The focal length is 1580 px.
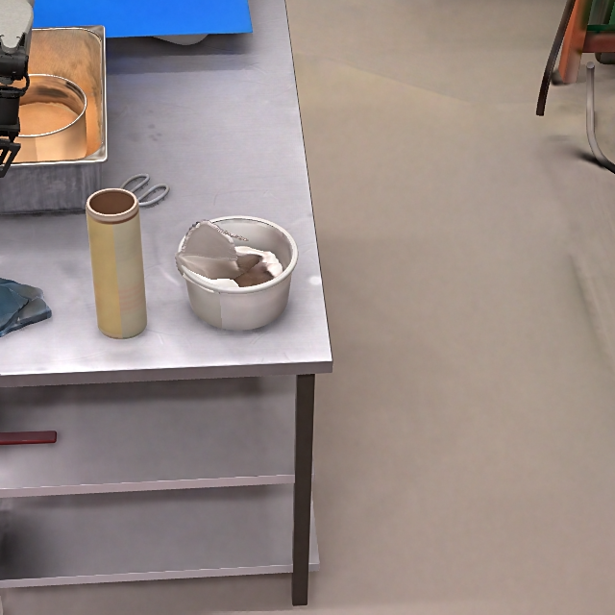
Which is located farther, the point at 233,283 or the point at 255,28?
the point at 255,28

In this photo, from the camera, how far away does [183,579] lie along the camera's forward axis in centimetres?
370.5

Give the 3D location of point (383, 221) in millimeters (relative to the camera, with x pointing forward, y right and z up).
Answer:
(4693, 227, 255)

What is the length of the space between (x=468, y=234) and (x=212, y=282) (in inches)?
69.18

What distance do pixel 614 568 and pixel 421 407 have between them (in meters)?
0.68

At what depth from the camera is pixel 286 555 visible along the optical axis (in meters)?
3.58

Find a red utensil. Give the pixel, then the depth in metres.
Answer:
(26, 437), 3.396 metres

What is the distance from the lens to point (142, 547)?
3.59 meters

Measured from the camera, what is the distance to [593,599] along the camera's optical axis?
12.100 feet

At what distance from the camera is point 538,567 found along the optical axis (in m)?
3.75

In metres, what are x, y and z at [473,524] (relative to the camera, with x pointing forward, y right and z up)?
(3.847, 0.403, -0.527)

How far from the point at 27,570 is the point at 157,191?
2.940 feet

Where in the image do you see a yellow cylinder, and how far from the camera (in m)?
(117, 236), 2.917 m

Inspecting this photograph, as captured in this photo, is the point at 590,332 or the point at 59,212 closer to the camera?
the point at 59,212

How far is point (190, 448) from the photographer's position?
3.40m

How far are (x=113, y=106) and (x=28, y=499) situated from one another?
3.072 feet

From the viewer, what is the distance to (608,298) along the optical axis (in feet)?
14.64

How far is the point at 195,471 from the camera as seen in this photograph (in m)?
3.35

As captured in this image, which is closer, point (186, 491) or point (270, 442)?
point (270, 442)
